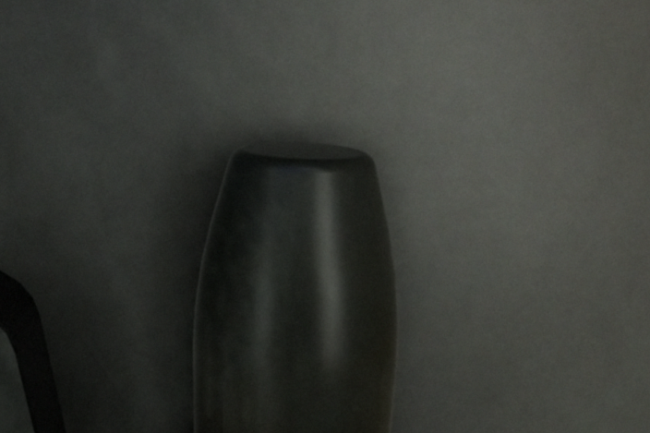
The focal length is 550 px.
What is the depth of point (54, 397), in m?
0.12
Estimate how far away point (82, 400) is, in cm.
12.4
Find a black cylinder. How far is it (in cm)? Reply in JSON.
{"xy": [322, 423], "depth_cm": 8.9}
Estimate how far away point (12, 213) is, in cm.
11.0
